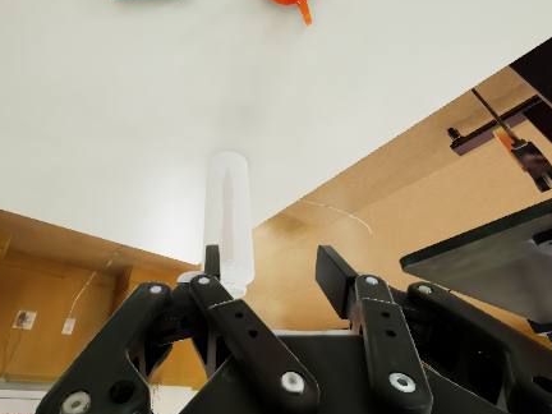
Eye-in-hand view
Operator: What's the depth of the spot at pixel (99, 406) in this frame, in inches?
Robot: 2.3 inches
Operator: Depth of the spot at pixel (155, 194) from the viewer, in inches?
Robot: 15.9 inches
Operator: Relative to the camera, is the spot at pixel (490, 327) nearer than the spot at pixel (463, 51)? Return a boolean.
Robot: True
